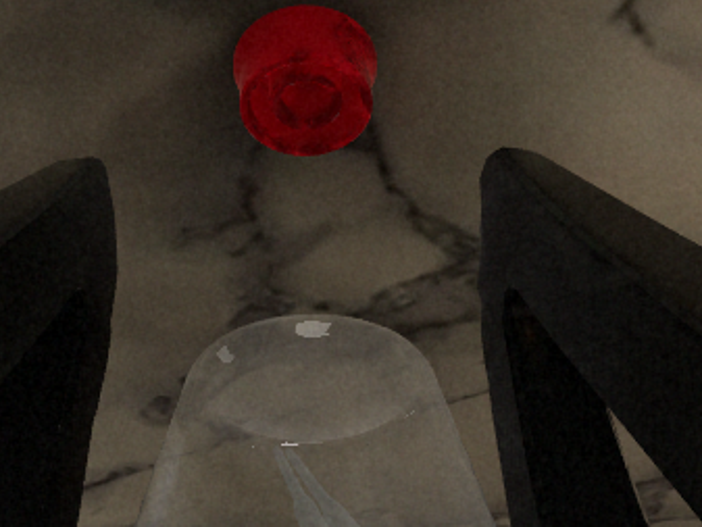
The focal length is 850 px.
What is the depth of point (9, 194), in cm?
7.2
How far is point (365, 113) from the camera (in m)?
0.102
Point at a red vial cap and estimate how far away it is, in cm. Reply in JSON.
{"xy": [328, 57], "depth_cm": 9.7}
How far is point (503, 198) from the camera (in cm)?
8.0
